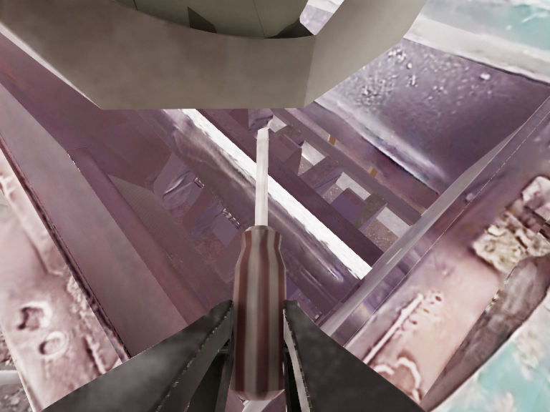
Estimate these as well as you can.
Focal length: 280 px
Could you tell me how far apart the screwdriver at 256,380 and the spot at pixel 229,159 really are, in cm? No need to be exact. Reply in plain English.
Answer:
The segment joining the screwdriver at 256,380 and the spot at pixel 229,159 has a length of 33 centimetres.
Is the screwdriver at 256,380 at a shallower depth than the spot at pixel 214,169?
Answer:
Yes.
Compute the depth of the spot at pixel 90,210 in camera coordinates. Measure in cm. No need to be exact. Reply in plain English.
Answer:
The estimated depth of the spot at pixel 90,210 from the camera is 37 centimetres.
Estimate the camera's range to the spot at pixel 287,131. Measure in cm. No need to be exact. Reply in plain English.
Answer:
The z-distance from the camera to the spot at pixel 287,131 is 70 centimetres.
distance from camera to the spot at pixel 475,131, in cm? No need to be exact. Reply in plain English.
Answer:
The spot at pixel 475,131 sits 48 centimetres from the camera.
